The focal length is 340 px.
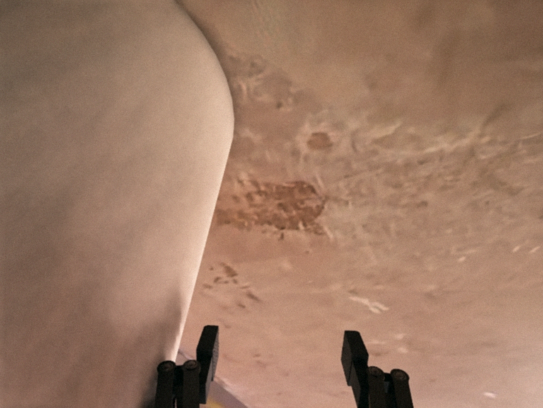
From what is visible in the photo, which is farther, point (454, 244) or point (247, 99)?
point (454, 244)

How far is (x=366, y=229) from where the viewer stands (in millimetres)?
377

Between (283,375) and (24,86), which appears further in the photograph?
(283,375)

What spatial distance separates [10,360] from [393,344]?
57.7 centimetres

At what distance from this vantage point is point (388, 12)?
22.7 cm

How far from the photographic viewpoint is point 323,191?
346mm

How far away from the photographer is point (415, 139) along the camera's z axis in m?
0.292

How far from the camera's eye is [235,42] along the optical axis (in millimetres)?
254

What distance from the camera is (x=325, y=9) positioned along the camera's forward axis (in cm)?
23.1

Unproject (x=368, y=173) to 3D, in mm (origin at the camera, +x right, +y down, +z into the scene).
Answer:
(91, -29, 323)

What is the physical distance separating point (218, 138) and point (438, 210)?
0.773ft

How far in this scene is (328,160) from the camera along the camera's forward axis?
12.52 inches

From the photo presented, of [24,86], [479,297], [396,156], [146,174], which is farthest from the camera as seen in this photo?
[479,297]

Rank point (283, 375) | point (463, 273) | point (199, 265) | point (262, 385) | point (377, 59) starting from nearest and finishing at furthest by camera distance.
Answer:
point (199, 265) < point (377, 59) < point (463, 273) < point (283, 375) < point (262, 385)

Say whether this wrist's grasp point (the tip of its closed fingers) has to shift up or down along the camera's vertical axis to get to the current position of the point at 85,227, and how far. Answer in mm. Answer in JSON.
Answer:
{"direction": "up", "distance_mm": 62}

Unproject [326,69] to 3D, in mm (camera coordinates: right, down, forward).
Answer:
(41, -101, 259)

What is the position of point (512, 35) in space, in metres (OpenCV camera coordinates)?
(0.160, -0.112, 0.228)

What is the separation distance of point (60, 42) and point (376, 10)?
18.9 centimetres

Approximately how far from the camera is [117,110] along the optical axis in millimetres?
150

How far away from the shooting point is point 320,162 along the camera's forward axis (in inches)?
12.63

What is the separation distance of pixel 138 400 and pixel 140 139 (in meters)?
0.106

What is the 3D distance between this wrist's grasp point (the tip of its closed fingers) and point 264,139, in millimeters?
191

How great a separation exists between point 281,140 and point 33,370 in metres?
0.251

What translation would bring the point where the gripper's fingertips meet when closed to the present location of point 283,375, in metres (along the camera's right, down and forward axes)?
(0.021, 0.289, 0.552)

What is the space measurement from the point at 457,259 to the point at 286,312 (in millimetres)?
257

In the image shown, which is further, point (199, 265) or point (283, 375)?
point (283, 375)

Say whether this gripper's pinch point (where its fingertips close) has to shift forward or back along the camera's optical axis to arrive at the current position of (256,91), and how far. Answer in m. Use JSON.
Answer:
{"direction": "forward", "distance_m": 0.108}
